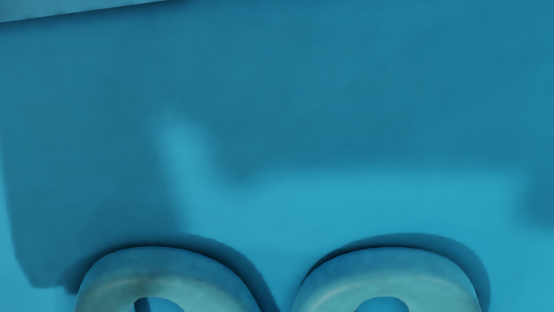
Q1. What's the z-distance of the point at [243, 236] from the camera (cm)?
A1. 9.8 centimetres

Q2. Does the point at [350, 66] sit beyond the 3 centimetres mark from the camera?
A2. Yes

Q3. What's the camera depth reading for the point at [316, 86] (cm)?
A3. 8.0 centimetres

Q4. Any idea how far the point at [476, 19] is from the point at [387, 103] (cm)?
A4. 1.6 centimetres

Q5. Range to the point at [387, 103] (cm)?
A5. 8.2 centimetres

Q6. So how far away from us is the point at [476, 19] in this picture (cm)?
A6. 7.4 centimetres

